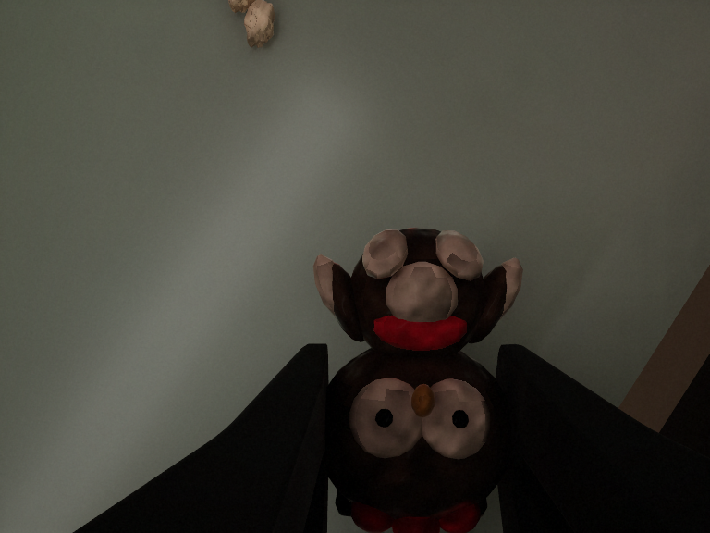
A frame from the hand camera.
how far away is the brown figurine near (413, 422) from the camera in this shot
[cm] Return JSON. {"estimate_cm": 9}
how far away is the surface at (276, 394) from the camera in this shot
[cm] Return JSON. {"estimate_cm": 8}
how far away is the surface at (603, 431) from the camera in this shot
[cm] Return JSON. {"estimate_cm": 7}
